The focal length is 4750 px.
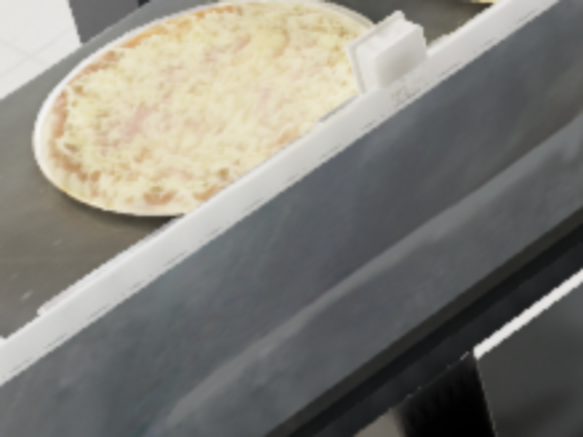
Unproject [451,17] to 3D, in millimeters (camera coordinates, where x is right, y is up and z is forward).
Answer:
(154, 194, 4574)

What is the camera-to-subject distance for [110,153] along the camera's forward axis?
4488 mm

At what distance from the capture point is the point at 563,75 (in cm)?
420.2

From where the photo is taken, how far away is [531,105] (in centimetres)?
418.8

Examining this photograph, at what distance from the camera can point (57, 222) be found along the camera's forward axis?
4447mm

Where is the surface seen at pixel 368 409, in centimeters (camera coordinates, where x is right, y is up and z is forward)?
(6.7, -16.6, 413.2)

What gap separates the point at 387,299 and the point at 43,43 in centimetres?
222.8

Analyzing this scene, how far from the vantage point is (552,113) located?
4.209 meters

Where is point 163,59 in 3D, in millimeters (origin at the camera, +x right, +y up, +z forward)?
(-124, 153, 4609)

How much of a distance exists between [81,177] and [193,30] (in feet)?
0.792

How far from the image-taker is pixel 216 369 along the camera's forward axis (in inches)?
159.40

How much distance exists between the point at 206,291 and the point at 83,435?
16.1 cm

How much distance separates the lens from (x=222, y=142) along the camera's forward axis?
4469 mm

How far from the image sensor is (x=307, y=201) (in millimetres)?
4052

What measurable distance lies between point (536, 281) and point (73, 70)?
0.633 meters

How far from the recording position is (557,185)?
4244 millimetres
